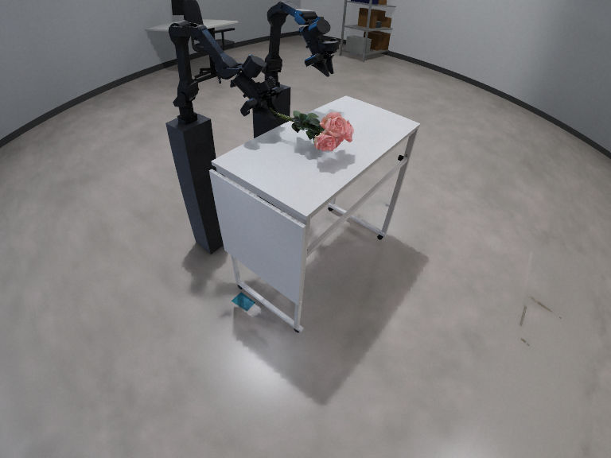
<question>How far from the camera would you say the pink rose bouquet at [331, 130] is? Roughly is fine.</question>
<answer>0.90 m</answer>
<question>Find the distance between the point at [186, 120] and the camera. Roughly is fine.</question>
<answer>1.13 m</answer>
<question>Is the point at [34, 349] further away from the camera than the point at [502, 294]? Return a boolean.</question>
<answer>False</answer>
